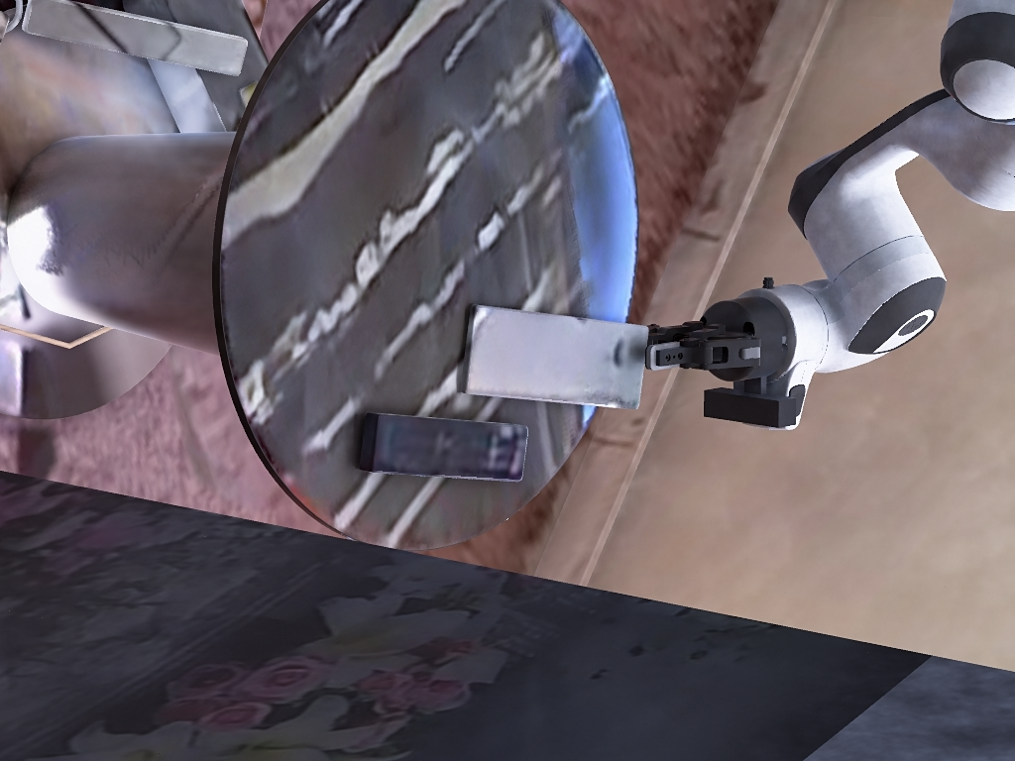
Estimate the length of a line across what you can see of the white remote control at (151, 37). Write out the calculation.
Actual size ≈ 21.2 cm
Endpoints: (25, 12), (244, 57)
Size in the image = √((244 − 25)² + (57 − 12)²) = 224 px
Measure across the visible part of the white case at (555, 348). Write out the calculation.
Actual size ≈ 7.5 cm
Endpoints: (549, 401), (560, 315)
Size in the image = √((560 − 549)² + (401 − 315)²) = 87 px
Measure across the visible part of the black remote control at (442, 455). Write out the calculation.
Actual size ≈ 4.8 cm
Endpoints: (441, 476), (446, 418)
Size in the image = √((446 − 441)² + (476 − 418)²) = 58 px
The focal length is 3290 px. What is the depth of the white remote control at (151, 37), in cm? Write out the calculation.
Distance = focal length × actual size / size in the image = 3290 × 21.2 / 224 = 311.4 cm
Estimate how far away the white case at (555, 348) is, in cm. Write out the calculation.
Distance = focal length × actual size / size in the image = 3290 × 7.5 / 87 = 283.6 cm
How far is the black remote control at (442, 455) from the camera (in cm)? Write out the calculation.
Distance = focal length × actual size / size in the image = 3290 × 4.8 / 58 = 272.3 cm
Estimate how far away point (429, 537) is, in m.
2.76
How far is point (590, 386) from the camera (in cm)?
287.2
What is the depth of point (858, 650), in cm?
195.4
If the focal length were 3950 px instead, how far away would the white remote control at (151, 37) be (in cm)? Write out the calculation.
Distance = focal length × actual size / size in the image = 3950 × 21.2 / 224 = 373.8 cm
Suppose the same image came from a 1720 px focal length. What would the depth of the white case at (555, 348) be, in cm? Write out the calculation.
Distance = focal length × actual size / size in the image = 1720 × 7.5 / 87 = 148.3 cm
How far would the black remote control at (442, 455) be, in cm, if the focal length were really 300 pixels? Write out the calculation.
Distance = focal length × actual size / size in the image = 300 × 4.8 / 58 = 24.8 cm
